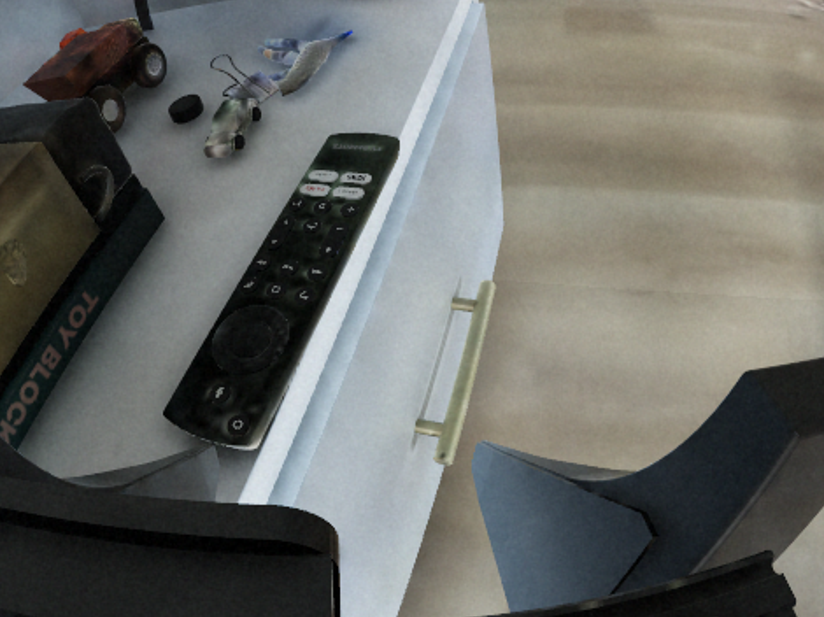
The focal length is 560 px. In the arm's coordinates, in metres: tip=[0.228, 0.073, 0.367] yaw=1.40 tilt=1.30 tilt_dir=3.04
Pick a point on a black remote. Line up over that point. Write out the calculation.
Black remote: pixel (228, 370)
Where the gripper would land: (451, 609)
Offset right in the picture ≈ -0.041 m
Offset up in the picture ≈ 0.037 m
Picture right, in the arm's axes = (cos(yaw), sin(yaw)) = (cos(1.40), sin(1.40)) = (0.170, 0.985)
Picture up, in the arm's axes = (-sin(yaw), cos(yaw)) = (-0.985, 0.170)
Move = offset right * picture right + offset up * picture up = -0.041 * (0.170, 0.985) + 0.037 * (-0.985, 0.170) = (-0.043, -0.034) m
New position = tip + move = (0.228, 0.073) + (-0.043, -0.034) = (0.185, 0.039) m
Length of the move = sqrt((-0.043)^2 + (-0.034)^2) = 0.055 m
Lined up before the move (within 0.02 m)? 0.055 >= 0.02, so no
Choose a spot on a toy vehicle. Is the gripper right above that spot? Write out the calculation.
Toy vehicle: pixel (79, 62)
Where the gripper would land: (451, 609)
Offset right in the picture ≈ -0.165 m
Offset up in the picture ≈ 0.249 m
Picture right, in the arm's axes = (cos(yaw), sin(yaw)) = (cos(1.40), sin(1.40)) = (0.170, 0.985)
Picture up, in the arm's axes = (-sin(yaw), cos(yaw)) = (-0.985, 0.170)
Move = offset right * picture right + offset up * picture up = -0.165 * (0.170, 0.985) + 0.249 * (-0.985, 0.170) = (-0.273, -0.120) m
New position = tip + move = (0.228, 0.073) + (-0.273, -0.120) = (-0.045, -0.047) m
Length of the move = sqrt((-0.273)^2 + (-0.120)^2) = 0.298 m
Lined up (within 0.02 m)? 0.298 >= 0.02, so no
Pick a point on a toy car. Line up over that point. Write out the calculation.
Toy car: pixel (232, 123)
Where the gripper would land: (451, 609)
Offset right in the picture ≈ -0.063 m
Offset up in the picture ≈ 0.196 m
Picture right, in the arm's axes = (cos(yaw), sin(yaw)) = (cos(1.40), sin(1.40)) = (0.170, 0.985)
Picture up, in the arm's axes = (-sin(yaw), cos(yaw)) = (-0.985, 0.170)
Move = offset right * picture right + offset up * picture up = -0.063 * (0.170, 0.985) + 0.196 * (-0.985, 0.170) = (-0.204, -0.029) m
New position = tip + move = (0.228, 0.073) + (-0.204, -0.029) = (0.024, 0.044) m
Length of the move = sqrt((-0.204)^2 + (-0.029)^2) = 0.206 m
Lined up before the move (within 0.02 m)? 0.206 >= 0.02, so no
